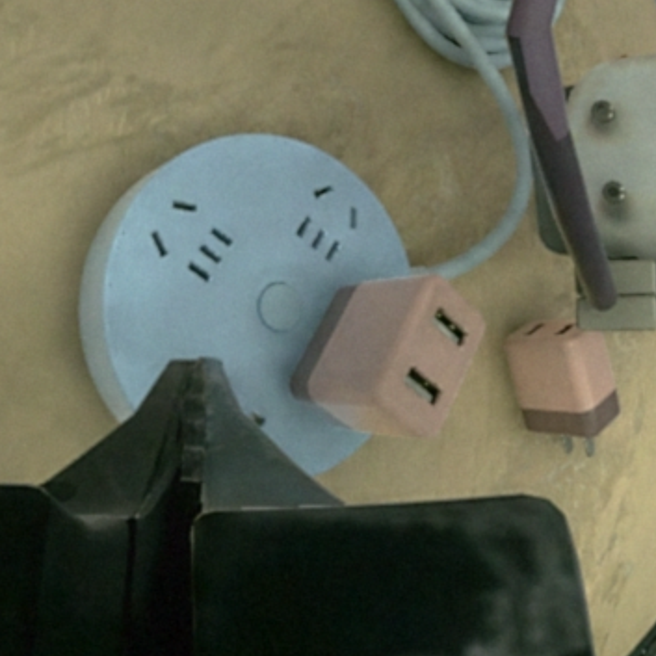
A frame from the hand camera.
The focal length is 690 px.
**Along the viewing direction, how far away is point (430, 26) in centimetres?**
27.4 centimeters.

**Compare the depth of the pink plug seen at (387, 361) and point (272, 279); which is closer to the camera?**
The pink plug seen at (387, 361).

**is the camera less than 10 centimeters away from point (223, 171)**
No.

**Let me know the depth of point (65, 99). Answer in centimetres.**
20.1 centimeters.

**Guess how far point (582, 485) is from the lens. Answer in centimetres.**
33.5 centimeters.

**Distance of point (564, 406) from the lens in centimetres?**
28.0 centimeters.

